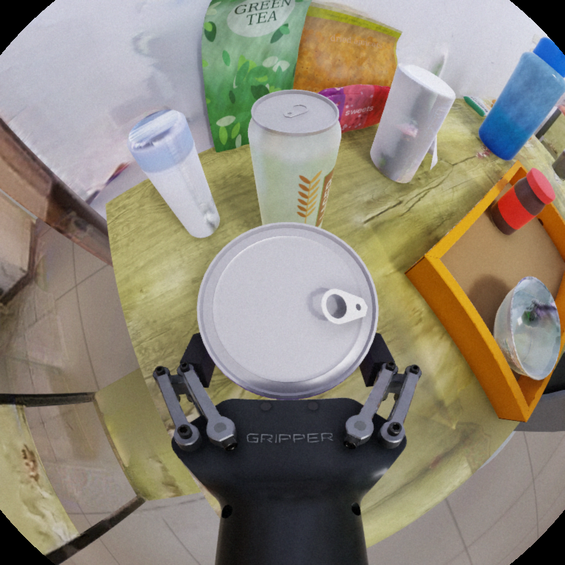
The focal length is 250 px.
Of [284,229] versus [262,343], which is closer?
[262,343]

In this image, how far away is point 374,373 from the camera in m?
0.12

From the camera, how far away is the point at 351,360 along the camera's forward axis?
0.12 metres

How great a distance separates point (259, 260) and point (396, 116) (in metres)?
0.25

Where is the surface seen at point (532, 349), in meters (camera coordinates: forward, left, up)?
(0.206, -0.335, -0.089)

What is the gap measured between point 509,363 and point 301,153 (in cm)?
30.3

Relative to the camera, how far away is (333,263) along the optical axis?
14.2 centimetres

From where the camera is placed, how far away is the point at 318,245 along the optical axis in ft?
0.48

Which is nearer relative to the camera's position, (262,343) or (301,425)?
(301,425)

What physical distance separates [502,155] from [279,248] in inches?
22.23

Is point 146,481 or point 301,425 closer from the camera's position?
point 301,425

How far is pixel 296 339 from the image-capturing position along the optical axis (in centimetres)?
12.8

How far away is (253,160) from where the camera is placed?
161 millimetres

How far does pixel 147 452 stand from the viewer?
0.46 metres

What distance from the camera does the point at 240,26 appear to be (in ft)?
0.53

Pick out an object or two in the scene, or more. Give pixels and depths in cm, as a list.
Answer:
- white roll (406,139): 24.1 cm
- blue water bottle (500,135): 30.4 cm
- beer can (290,190): 16.7 cm
- jar (522,204): 22.1 cm
- white container (188,196): 21.0 cm
- pale blue bowl (530,313): 22.0 cm

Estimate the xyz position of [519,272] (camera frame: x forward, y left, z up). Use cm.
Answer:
(26.3, -36.8, 1.5)

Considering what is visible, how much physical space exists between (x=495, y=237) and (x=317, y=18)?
1.319ft
